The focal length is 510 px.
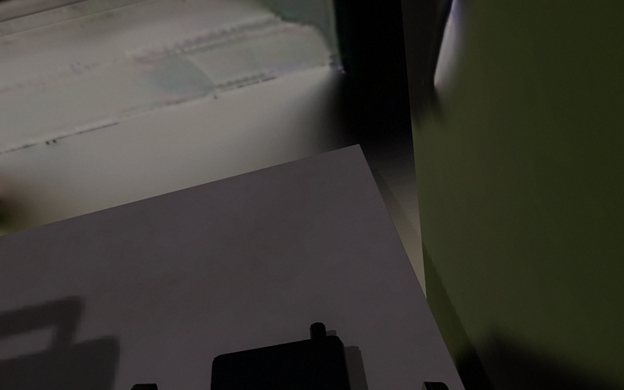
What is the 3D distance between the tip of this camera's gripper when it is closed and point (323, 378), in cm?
6.8

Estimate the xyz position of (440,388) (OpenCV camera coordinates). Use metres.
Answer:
(0.035, 0.053, 0.139)

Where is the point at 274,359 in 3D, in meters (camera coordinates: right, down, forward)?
(-0.017, 0.076, 0.234)

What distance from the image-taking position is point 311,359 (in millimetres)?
231

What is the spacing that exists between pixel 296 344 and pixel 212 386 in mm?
42

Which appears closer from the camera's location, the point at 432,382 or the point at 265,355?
the point at 432,382

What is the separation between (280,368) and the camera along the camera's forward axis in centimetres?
23.0

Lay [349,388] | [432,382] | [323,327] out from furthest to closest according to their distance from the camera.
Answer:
[323,327], [349,388], [432,382]

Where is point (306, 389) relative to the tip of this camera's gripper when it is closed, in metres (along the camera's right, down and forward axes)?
(0.004, 0.021, 0.062)

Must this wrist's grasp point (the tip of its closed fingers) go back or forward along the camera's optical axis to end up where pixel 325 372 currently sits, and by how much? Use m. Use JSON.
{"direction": "forward", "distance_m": 0.067}

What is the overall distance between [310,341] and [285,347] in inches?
0.47

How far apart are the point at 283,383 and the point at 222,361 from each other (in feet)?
0.107

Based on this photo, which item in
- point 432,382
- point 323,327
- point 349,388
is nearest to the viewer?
point 432,382

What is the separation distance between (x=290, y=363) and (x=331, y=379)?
2.1 centimetres

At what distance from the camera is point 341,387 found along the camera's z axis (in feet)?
0.719

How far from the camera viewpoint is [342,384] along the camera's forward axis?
22.0 centimetres

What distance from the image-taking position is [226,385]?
228 millimetres

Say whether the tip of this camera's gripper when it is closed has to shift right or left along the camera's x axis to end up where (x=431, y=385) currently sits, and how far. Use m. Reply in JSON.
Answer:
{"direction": "right", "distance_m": 0.039}

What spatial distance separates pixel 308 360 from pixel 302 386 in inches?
0.51

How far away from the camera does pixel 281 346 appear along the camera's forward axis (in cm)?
24.0

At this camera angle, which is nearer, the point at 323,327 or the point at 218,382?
the point at 218,382

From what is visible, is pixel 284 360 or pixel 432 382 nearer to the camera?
pixel 432 382

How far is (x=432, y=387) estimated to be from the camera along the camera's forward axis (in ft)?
0.457

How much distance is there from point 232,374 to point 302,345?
3.4cm

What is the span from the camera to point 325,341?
0.779 ft

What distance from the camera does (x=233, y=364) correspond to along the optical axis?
0.773 ft

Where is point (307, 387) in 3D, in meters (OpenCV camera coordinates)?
(-0.002, 0.084, 0.221)
